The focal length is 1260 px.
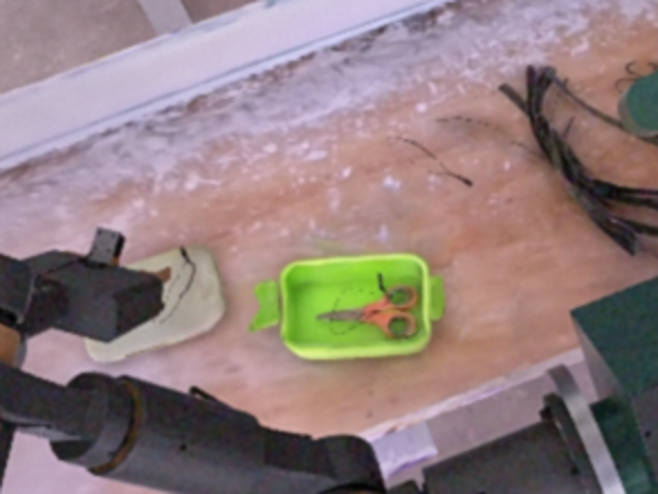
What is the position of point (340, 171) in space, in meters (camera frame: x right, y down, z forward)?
(0.014, -0.092, 1.539)

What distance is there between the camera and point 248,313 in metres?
1.474

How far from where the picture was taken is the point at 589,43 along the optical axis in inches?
60.96

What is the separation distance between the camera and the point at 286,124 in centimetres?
159.0

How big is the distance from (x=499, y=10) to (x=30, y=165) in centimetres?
62.6

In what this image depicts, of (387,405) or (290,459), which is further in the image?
(387,405)

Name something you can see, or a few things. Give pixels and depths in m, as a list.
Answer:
- long white board (225, 50): 1.607 m
- green plastic container (320, 288): 1.466 m
- orange scissors (389, 310): 1.429 m

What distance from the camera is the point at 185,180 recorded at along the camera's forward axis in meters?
1.583

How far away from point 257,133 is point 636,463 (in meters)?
0.768

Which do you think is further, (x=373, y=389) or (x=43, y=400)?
(x=373, y=389)

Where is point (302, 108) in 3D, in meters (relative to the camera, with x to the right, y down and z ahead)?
(-0.034, -0.174, 1.596)

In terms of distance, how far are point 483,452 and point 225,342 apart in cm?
52.0

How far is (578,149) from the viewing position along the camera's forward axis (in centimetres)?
148.0

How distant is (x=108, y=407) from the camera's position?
0.878m

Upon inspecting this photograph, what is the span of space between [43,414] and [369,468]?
298mm

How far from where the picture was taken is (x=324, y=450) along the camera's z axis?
1.037 m

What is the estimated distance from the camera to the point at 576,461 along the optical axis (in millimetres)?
957

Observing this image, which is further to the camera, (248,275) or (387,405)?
(248,275)
